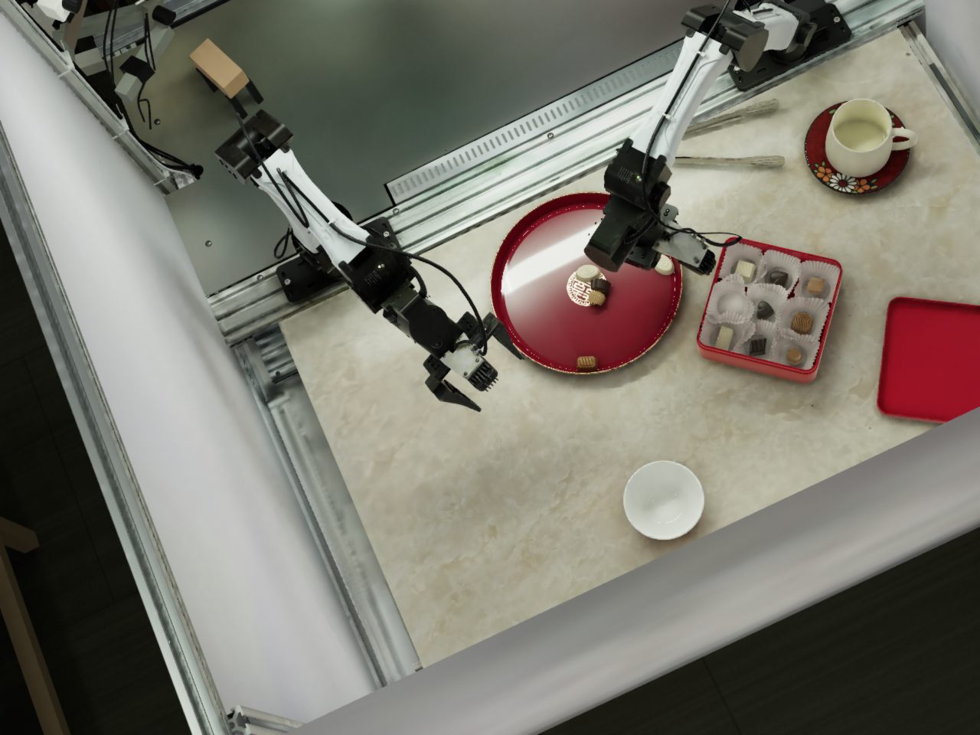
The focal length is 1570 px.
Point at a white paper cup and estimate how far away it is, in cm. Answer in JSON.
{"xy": [789, 307], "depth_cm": 237.9}
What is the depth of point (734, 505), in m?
2.323
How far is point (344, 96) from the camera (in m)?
2.621
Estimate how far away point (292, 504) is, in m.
2.423
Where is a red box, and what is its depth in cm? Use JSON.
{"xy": [768, 367], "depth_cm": 233.6}
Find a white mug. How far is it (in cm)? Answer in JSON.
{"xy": [866, 147], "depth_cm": 244.0}
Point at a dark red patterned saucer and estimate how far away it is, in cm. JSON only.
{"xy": [820, 126], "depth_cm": 245.7}
